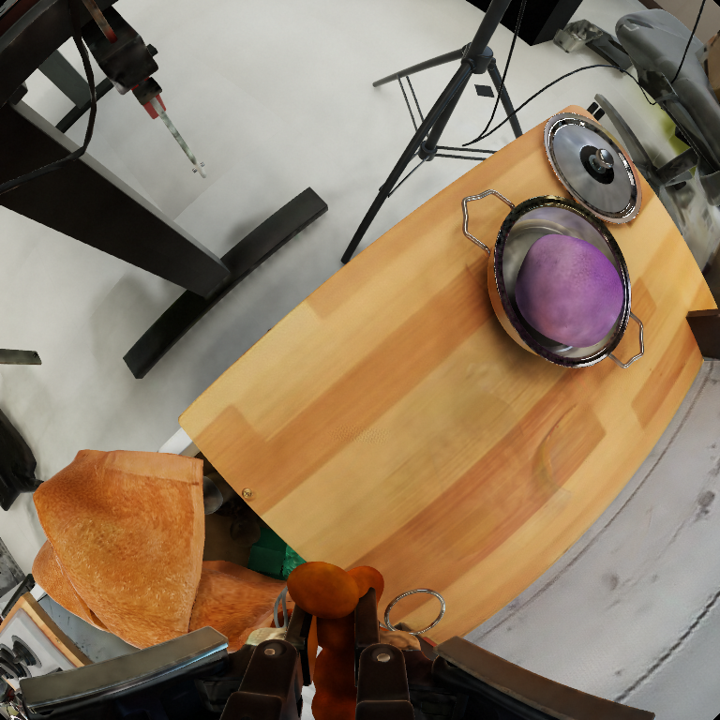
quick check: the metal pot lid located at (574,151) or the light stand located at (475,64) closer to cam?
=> the metal pot lid
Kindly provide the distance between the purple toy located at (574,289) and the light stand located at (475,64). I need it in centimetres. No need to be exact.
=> 49 centimetres
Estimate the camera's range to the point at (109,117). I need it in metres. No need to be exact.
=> 0.74 metres
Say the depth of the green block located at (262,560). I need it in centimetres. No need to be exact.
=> 26 centimetres
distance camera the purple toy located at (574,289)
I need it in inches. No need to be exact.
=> 5 inches
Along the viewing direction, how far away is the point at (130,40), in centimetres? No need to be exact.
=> 10 centimetres
